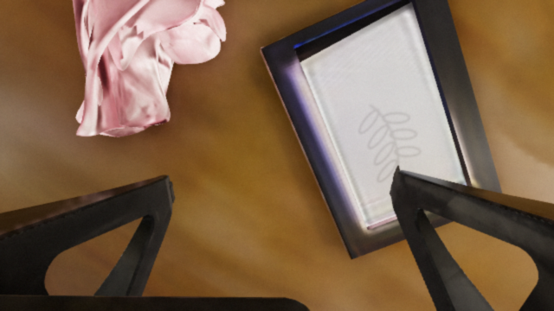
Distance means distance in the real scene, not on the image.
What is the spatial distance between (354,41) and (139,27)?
115mm

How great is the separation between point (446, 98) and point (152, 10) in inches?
6.60

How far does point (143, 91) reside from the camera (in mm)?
153

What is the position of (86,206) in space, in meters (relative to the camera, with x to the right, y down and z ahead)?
(-0.045, 0.012, 0.060)

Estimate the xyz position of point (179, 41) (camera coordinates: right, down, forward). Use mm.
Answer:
(-51, -60, 135)

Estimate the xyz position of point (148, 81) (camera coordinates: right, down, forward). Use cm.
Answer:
(-7.7, -4.4, 15.4)

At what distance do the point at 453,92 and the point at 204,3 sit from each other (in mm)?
151

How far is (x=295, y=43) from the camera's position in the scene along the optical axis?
0.151m

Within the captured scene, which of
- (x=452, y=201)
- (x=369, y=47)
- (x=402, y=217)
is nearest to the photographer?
(x=452, y=201)

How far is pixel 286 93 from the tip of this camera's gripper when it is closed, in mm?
70

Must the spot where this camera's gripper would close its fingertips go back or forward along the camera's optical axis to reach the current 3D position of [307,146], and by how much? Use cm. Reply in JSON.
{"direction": "forward", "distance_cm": 5.5}

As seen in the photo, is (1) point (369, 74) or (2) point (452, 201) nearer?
(2) point (452, 201)

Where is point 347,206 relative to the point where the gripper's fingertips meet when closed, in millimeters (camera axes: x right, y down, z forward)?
(44, 22, 63)

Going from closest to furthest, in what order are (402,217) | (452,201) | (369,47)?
(452,201)
(402,217)
(369,47)

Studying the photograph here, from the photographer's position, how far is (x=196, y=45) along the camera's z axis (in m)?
0.140

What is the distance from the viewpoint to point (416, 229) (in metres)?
0.090

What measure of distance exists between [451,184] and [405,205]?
0.85 inches

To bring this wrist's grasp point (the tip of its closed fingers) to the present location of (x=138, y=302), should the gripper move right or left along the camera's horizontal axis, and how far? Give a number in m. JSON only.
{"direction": "left", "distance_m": 0.017}

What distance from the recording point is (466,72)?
0.154 meters

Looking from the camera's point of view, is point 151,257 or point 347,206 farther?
point 347,206

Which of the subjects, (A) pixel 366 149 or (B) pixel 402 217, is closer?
(B) pixel 402 217

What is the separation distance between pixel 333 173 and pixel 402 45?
3.42 inches

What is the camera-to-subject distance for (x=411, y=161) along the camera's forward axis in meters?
0.168

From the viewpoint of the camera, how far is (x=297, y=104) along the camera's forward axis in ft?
0.518

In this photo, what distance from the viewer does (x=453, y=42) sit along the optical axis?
0.151 meters

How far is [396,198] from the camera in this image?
104mm

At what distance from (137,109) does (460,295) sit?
17.4cm
